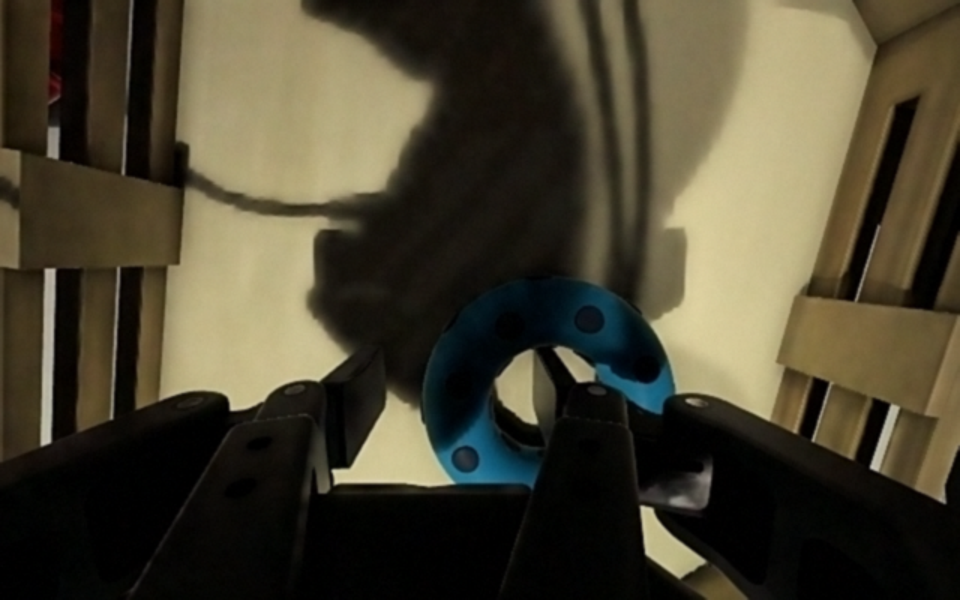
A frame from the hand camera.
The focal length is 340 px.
How far does pixel column 857, row 222 lie from the point of view of this shot (cm)? A rough figure will do.
Answer: 13 cm.
Looking at the image, how far left or right of the fingertips is pixel column 795, row 258 (cm)? A rough figure will do.
Answer: Right 14 cm.
Please estimate the fingertips' distance from pixel column 512, row 131. Give it in cm. A rough figure will do.
Answer: 9 cm.
up or down, tool frame, gripper line to pixel column 795, row 258, how far
Give it in cm. A rough figure will do.
Answer: Up 4 cm.
